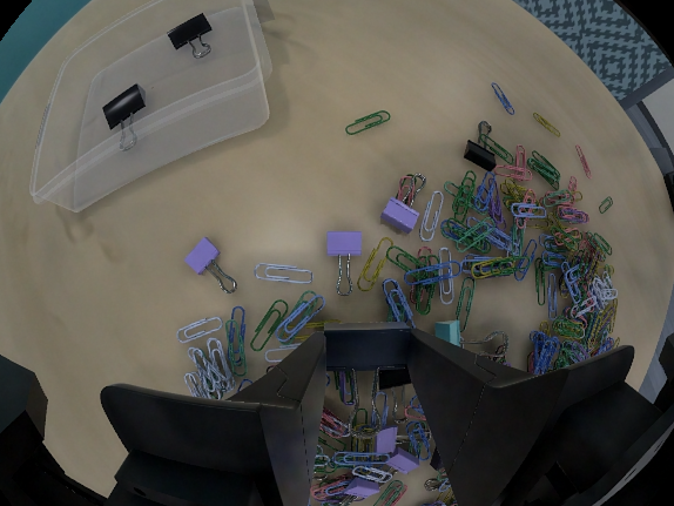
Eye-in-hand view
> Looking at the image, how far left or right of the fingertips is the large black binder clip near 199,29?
Left 111 mm.
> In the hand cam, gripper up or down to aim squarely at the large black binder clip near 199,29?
Up.
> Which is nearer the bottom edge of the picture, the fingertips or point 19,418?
Point 19,418.
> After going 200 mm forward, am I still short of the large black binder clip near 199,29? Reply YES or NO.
NO.
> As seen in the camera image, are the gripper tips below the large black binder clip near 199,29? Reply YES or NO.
YES.
